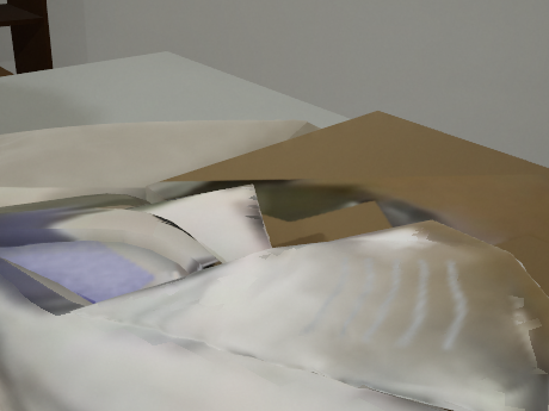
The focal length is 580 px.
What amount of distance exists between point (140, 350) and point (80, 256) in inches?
2.94

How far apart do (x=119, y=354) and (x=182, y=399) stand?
0.076ft

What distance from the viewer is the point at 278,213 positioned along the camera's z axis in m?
0.413

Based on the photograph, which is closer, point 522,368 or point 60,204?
point 522,368

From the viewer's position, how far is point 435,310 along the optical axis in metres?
0.175

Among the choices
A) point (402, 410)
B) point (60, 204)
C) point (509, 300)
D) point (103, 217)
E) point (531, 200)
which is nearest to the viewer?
point (402, 410)

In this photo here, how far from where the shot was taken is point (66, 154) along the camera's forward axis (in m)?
0.494

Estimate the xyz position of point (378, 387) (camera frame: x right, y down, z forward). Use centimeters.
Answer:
(2.6, 4.5, 14.6)

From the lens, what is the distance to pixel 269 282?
189 mm

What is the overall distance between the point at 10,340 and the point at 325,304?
92mm

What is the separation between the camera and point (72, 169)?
1.507 feet

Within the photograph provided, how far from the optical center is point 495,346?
0.539 feet

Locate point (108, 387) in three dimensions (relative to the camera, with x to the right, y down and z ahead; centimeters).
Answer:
(-4.3, 4.7, 14.8)

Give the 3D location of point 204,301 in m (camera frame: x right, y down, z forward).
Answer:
(-0.021, 0.029, 0.174)

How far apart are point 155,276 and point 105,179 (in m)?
0.264

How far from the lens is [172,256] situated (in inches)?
8.66

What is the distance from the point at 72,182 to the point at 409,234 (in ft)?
0.987

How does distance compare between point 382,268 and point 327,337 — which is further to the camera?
point 382,268

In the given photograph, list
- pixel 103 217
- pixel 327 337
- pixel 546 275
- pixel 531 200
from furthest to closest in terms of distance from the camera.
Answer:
pixel 531 200 → pixel 546 275 → pixel 103 217 → pixel 327 337

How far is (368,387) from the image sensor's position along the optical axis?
14.9 centimetres

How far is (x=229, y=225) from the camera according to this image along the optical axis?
0.804 feet

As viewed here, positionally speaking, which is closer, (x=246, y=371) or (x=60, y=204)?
(x=246, y=371)

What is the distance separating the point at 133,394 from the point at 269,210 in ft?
0.907
